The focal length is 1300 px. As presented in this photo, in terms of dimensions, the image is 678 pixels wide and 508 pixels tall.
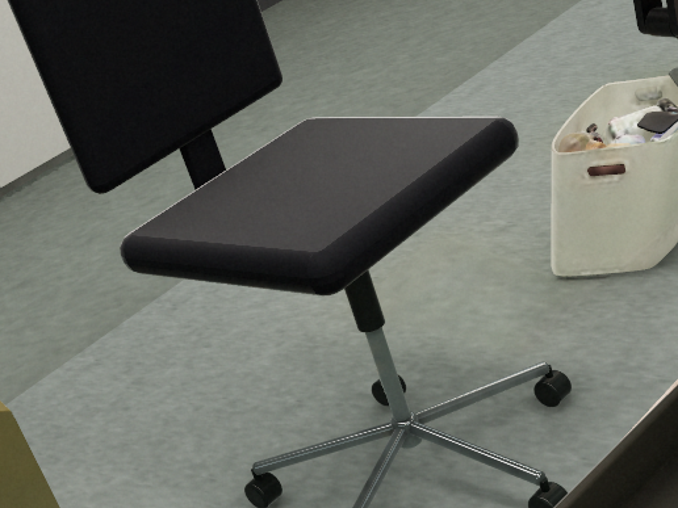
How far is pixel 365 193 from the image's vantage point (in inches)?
69.60

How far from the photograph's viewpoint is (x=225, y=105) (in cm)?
204.2

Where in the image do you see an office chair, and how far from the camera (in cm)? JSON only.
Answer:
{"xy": [337, 197], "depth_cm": 178.7}

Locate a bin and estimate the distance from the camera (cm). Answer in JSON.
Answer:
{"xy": [618, 179], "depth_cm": 233.2}

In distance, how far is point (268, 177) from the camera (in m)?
1.945

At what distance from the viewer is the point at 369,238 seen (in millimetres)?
1667

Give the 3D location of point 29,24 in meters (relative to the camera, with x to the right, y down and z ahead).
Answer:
(-0.416, -0.308, 1.799)

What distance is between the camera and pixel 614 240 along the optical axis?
96.30 inches

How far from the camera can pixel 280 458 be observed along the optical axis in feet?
6.909

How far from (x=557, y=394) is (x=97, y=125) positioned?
2.801 feet

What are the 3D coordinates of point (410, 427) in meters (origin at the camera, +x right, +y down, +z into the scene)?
(0.113, 0.273, 2.024)

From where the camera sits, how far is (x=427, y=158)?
1.818 meters

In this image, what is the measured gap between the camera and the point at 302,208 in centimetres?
179.1
